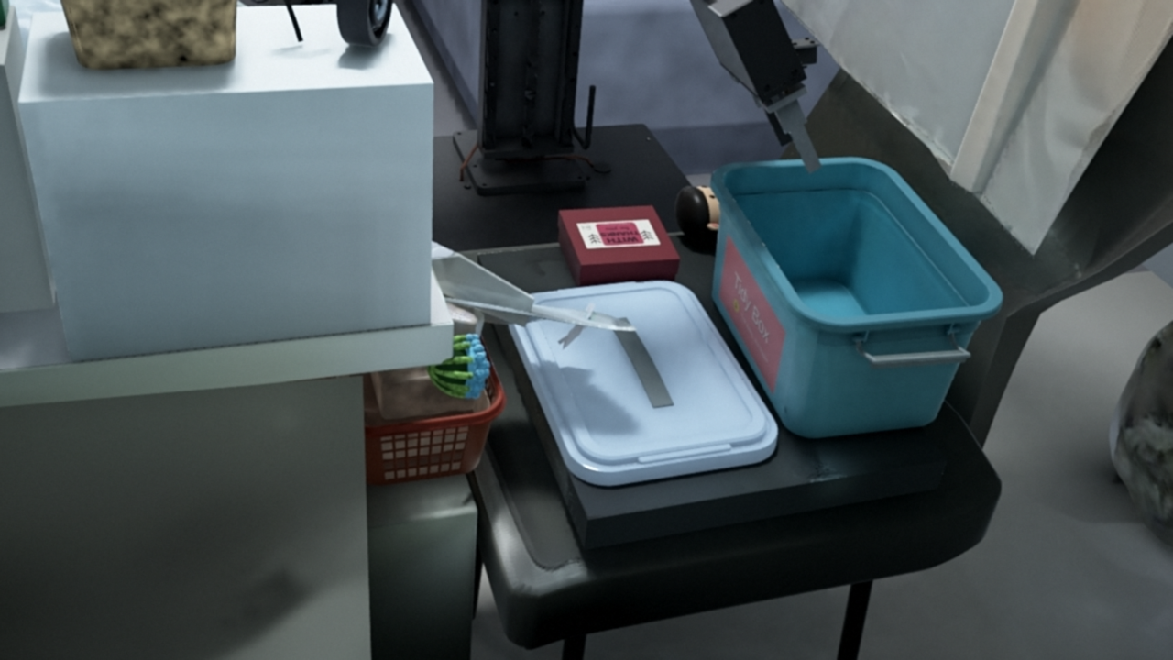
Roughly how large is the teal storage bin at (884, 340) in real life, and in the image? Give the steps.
Actual span ~ 28.4 cm
Edge pixels: (714, 303), (1000, 289)
Span in the image = sqrt((1000 - 714)**2 + (303 - 289)**2) = 286 px
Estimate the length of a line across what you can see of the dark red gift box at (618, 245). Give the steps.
Actual span ~ 12.0 cm
Edge pixels: (561, 249), (672, 243)
Span in the image = sqrt((672 - 561)**2 + (249 - 243)**2) = 111 px
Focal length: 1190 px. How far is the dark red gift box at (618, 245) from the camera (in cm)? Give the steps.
Distance = focal length * actual span / span in the image = 1190 * 12.0 / 111 = 128.6 cm
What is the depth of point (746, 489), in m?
1.027
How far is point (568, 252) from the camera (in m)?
1.261
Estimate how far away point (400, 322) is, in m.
0.832
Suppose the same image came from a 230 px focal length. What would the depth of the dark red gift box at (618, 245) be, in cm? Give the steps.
Distance = focal length * actual span / span in the image = 230 * 12.0 / 111 = 24.9 cm
